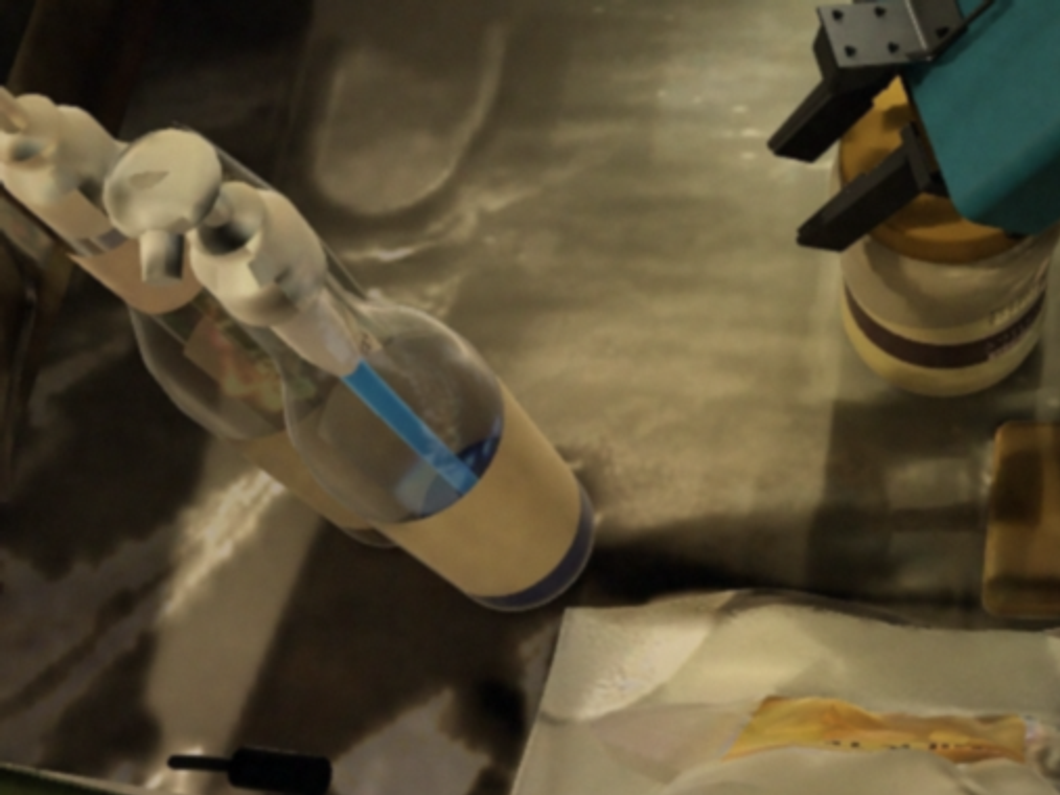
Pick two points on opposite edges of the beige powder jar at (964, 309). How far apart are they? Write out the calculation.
Physical size ≈ 9.7 cm
Edges: (844, 322), (1049, 301)
Size in the image = sqrt((1049 - 844)^2 + (322 - 301)^2) = 206 px
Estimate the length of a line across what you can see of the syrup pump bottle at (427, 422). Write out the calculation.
Physical size ≈ 7.5 cm
Edges: (333, 497), (493, 371)
Size in the image = sqrt((493 - 333)^2 + (497 - 371)^2) = 204 px
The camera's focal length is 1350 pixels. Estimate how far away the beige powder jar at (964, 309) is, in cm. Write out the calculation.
Depth = focal length * physical size / size in the image = 1350 * 9.7 / 206 = 63.6 cm
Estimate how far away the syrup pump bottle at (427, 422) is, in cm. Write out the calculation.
Depth = focal length * physical size / size in the image = 1350 * 7.5 / 204 = 49.6 cm
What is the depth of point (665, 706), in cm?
52.3
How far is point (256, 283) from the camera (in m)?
0.387
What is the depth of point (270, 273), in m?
0.387
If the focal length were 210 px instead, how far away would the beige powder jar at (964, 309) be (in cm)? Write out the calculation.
Depth = focal length * physical size / size in the image = 210 * 9.7 / 206 = 9.9 cm
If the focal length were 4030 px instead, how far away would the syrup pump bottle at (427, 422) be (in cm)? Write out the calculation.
Depth = focal length * physical size / size in the image = 4030 * 7.5 / 204 = 148.2 cm
